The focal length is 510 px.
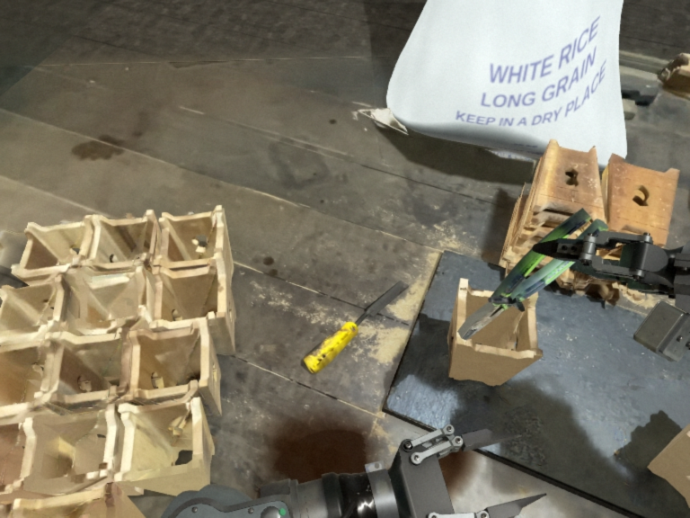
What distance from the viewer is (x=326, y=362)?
0.871 meters

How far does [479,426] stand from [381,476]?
38.6 centimetres

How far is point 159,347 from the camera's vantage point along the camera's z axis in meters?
0.777

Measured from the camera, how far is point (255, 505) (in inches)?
16.65

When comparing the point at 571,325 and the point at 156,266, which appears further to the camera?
the point at 571,325

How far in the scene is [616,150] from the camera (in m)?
1.018

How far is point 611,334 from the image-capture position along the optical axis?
2.924ft

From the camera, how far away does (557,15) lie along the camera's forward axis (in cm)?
82.3

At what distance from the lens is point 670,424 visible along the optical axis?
0.802 metres

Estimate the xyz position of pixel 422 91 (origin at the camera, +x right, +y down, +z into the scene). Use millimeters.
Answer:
(143, -308, 945)

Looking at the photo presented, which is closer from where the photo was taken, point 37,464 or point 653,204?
point 37,464

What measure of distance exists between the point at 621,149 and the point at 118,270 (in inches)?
38.29

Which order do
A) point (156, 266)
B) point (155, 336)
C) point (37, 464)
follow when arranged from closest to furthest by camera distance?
point (37, 464) < point (155, 336) < point (156, 266)

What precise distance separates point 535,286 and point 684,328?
169mm

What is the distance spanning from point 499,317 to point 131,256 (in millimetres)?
662

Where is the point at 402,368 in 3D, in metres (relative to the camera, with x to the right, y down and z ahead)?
(0.097, 0.184, 0.864)

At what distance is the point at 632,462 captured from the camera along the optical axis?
77.1cm
